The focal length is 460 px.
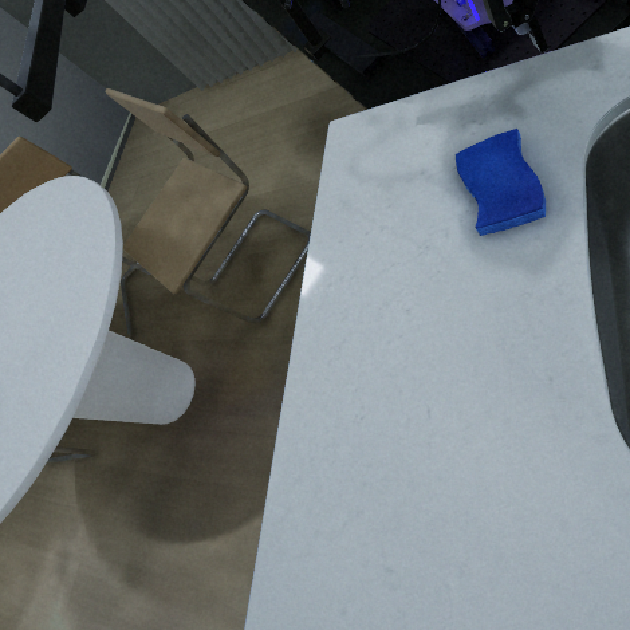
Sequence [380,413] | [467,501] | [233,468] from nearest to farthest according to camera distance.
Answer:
[467,501] < [380,413] < [233,468]

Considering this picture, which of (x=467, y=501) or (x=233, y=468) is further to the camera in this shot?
(x=233, y=468)

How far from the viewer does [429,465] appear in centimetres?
45.5

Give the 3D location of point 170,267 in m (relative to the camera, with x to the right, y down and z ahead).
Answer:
(-0.488, -0.171, 1.642)

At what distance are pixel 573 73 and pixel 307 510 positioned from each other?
575 mm

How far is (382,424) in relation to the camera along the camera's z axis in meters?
0.496

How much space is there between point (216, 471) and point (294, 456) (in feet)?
4.565

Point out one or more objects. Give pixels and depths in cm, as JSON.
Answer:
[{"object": "dining chair", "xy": [169, 249], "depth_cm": 168.4}, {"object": "blue sponge", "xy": [501, 189], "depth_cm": 47.2}]

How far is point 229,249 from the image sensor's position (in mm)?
2229

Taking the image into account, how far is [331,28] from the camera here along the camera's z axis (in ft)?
3.519

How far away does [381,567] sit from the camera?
1.488 feet

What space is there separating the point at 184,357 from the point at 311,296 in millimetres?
1656

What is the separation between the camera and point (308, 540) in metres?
0.504

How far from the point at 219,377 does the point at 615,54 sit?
176.5cm

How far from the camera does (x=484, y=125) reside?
0.540 meters

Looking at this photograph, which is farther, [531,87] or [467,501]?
[531,87]

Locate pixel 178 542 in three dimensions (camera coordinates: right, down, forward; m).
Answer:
(-0.479, 0.810, 1.824)

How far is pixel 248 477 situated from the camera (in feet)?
5.705
